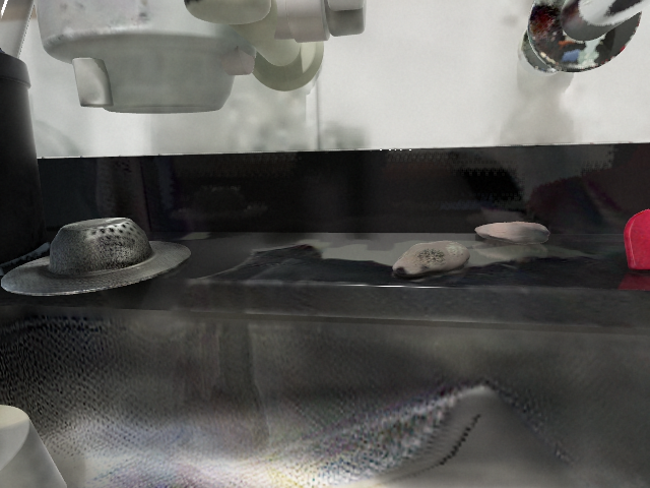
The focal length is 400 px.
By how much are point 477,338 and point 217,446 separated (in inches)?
6.06

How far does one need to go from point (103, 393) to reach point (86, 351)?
27mm

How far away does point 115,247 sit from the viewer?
20.7 cm

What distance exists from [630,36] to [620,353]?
0.15 meters

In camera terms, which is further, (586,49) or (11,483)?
(586,49)

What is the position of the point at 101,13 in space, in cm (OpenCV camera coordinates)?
(-9.3, -9.6, 16.5)

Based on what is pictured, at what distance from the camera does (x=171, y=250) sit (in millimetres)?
242

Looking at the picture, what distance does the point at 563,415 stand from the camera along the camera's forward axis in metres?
0.19

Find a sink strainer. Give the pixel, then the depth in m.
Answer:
(85, 242), 0.202 m

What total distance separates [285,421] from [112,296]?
113mm

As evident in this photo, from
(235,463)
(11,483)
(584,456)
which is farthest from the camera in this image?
(235,463)

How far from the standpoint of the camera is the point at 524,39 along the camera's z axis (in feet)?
0.81

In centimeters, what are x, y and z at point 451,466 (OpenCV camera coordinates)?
(6.5, 11.4, 20.3)

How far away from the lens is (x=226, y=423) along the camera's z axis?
22.0 centimetres

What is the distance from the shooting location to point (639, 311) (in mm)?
168

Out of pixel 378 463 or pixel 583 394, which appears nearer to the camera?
pixel 583 394

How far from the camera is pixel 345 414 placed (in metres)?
0.21

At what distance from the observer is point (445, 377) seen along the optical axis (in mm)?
194
